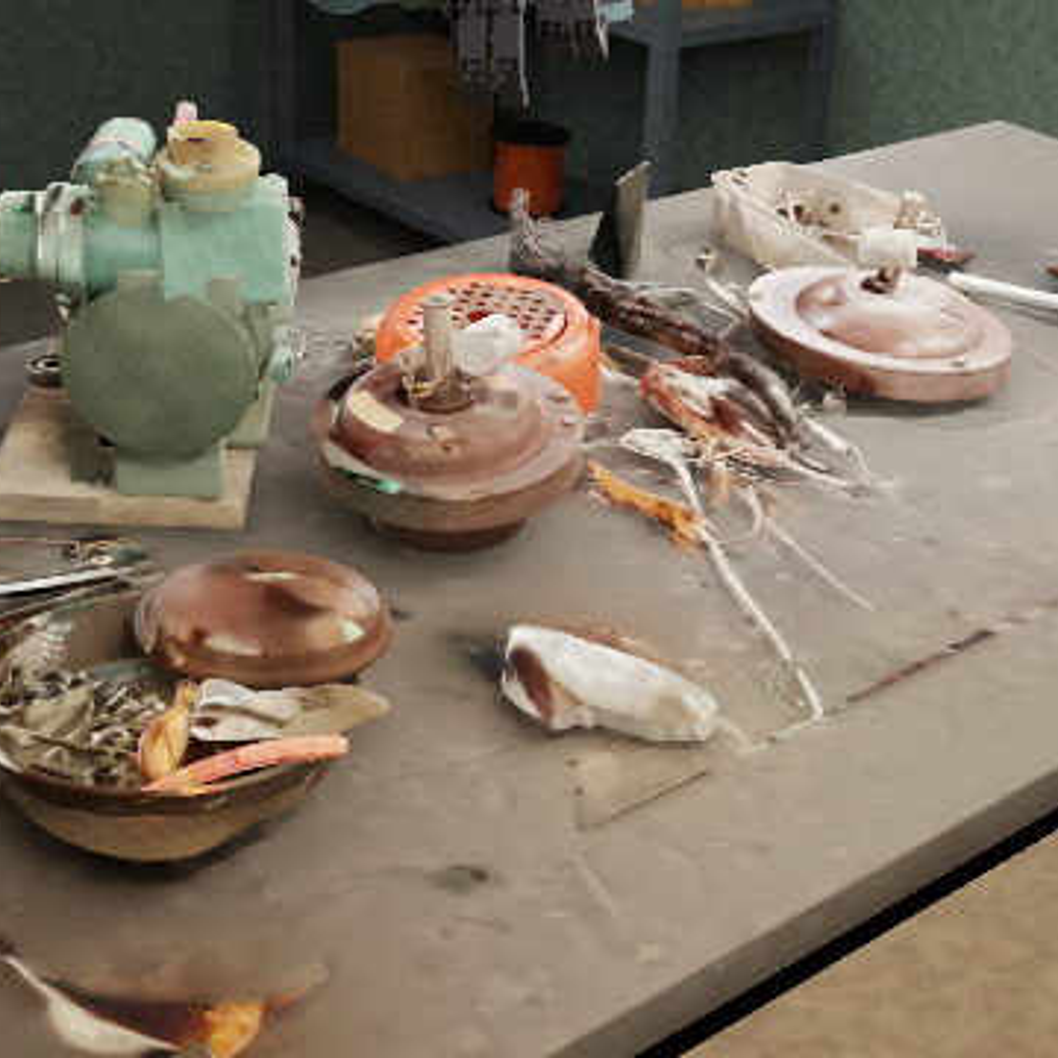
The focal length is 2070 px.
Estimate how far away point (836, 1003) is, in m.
0.905
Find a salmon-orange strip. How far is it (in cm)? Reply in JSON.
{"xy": [260, 750], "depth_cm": 91.7}
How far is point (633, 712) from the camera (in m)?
1.048
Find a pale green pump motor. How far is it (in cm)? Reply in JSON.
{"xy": [145, 277], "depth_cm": 112.1}
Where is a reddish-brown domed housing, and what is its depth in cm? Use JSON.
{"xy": [462, 409], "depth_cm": 119.3}
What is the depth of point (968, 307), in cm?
151.9
